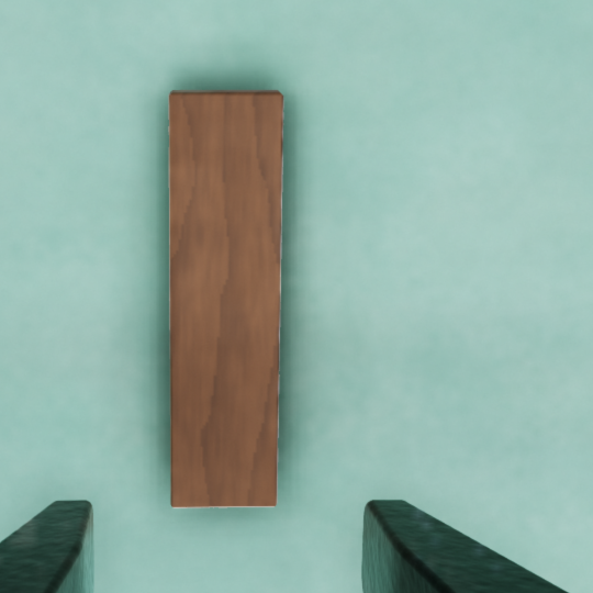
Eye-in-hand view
The point at (110, 530) sits 6 inches from the camera.
Measured from the camera, the point at (300, 534) is 6 inches away.
The range from the camera to the point at (156, 405) is 5 inches.
The picture puts the point at (347, 276) at a depth of 5 inches.
The camera sees the point at (86, 495) at a depth of 6 inches.
